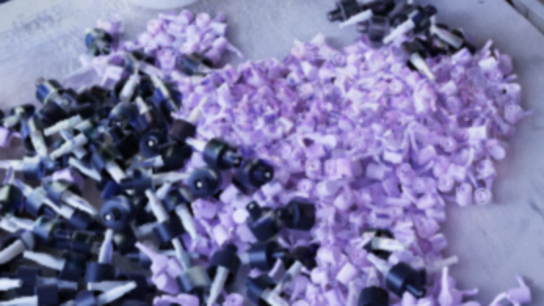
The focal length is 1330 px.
Depth to the point at [57, 174], please. Answer: 1.40 metres
If you measured straight from the point at [444, 253] to the point at [536, 88] with a ruler, what would you get? Answer: 0.27 metres
Depth to the point at [239, 281], please. Answer: 1.32 metres
I'd like to know the distance between the point at [239, 281] and the point at [57, 174]. Answer: 0.23 metres
